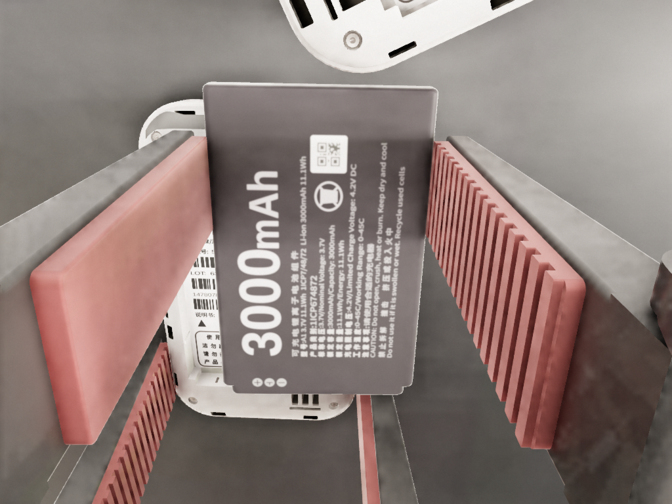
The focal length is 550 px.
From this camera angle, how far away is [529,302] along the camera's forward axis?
0.061 m

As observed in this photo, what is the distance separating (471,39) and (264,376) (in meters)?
0.107

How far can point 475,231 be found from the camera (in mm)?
83

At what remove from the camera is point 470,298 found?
0.085 meters

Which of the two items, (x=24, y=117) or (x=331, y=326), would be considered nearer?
(x=331, y=326)

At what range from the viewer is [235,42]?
155 millimetres

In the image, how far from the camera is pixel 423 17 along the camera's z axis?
0.315ft

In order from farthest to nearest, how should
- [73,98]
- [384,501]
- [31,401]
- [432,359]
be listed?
1. [432,359]
2. [73,98]
3. [384,501]
4. [31,401]

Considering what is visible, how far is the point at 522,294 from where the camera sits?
64 mm

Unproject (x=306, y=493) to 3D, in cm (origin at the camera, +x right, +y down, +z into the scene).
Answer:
(-1.2, 10.0, 22.8)

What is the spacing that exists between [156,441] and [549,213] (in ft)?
0.475

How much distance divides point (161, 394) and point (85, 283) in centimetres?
12.9

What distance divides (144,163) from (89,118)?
0.091 metres

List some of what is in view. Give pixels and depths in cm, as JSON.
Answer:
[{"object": "black battery", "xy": [291, 300], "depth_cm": 13.1}]

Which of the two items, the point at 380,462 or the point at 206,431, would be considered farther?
the point at 206,431

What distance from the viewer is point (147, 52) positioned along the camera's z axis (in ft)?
0.516

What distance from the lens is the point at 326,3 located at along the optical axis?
0.100 metres

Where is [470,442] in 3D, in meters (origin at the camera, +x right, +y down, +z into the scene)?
(0.052, 0.074, 0.214)
